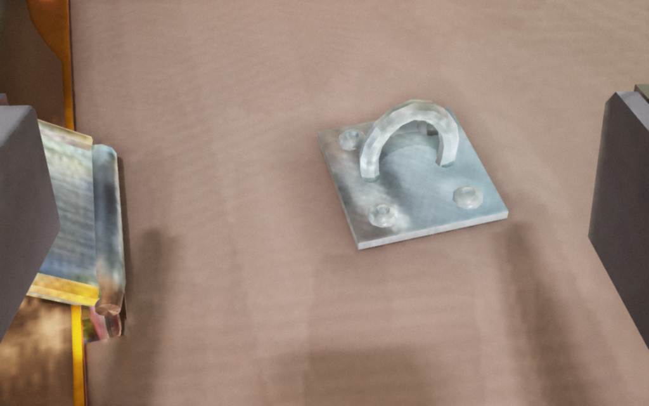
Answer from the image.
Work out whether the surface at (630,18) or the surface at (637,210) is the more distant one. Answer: surface at (630,18)
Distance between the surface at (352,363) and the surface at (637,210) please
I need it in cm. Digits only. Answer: 6.2
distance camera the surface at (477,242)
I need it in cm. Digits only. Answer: 13.6
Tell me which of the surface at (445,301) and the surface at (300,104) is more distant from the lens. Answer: surface at (300,104)
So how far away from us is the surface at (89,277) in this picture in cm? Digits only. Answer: 12.3
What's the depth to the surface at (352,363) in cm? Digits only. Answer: 12.0
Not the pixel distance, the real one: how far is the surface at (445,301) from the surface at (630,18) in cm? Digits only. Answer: 9.5
